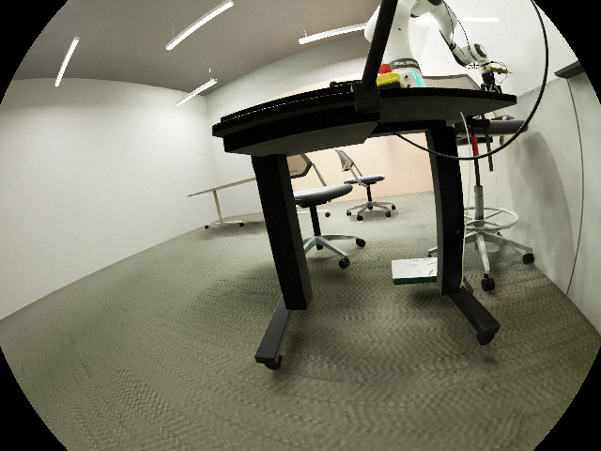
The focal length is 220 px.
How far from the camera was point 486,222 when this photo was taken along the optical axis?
2.988 feet

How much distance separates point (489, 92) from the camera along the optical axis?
12.00 inches

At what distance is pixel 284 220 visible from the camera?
2.452 ft

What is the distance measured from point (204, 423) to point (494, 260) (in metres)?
1.54

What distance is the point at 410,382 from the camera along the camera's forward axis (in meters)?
0.48

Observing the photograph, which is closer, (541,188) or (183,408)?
(183,408)

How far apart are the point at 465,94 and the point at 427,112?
0.532 ft

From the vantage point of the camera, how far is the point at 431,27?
1346 mm

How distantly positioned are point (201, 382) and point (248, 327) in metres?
0.36

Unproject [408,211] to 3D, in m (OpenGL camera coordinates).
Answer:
(1.297, 0.164, -2.476)

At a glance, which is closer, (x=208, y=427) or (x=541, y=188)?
(x=208, y=427)

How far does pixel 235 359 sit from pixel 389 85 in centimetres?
99.9

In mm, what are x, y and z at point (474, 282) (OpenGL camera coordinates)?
(851, -278, -833)

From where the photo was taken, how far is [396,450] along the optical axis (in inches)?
11.39

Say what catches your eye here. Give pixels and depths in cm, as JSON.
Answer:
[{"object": "office chair", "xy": [478, 222], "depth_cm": 95.8}]

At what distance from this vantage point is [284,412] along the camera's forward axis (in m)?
0.48

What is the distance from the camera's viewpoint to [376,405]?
0.44 metres

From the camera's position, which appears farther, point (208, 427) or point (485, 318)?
point (485, 318)
